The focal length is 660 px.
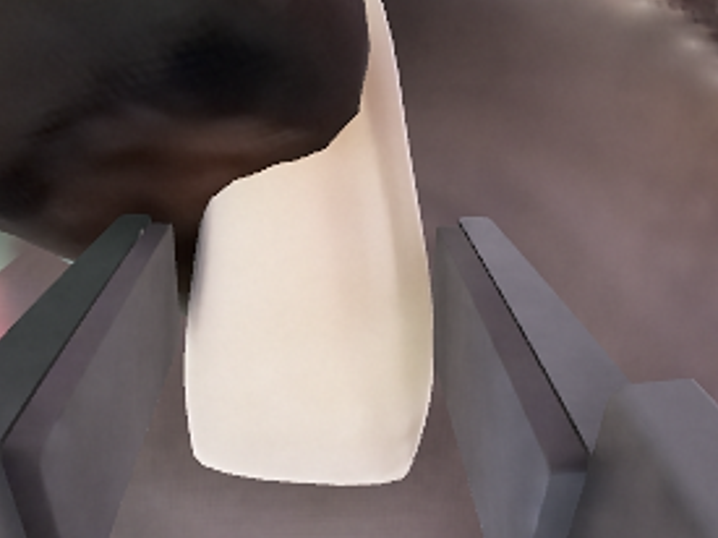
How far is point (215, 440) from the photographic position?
8.2 centimetres

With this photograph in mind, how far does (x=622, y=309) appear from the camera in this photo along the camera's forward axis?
0.325 feet

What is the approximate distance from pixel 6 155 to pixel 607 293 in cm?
9.2

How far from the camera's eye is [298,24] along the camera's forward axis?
67mm

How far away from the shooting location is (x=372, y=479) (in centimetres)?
8.4

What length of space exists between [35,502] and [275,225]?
4.6 cm

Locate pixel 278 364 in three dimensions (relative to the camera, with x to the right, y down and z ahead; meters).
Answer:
(-0.010, 0.012, 0.079)

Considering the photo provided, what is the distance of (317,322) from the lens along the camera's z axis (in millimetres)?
80

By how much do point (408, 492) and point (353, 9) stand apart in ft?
0.226

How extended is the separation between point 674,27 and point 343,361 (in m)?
0.058

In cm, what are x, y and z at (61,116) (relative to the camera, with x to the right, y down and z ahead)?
(-3.6, -1.8, 7.2)

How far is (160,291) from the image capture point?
0.078 meters

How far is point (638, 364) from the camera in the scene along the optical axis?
0.305ft

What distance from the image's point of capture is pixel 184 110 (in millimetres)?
72

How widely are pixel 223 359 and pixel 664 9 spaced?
0.070 meters

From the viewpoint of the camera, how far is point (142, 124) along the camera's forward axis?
0.073m

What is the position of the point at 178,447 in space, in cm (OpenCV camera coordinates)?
(-2.8, 2.9, 10.0)
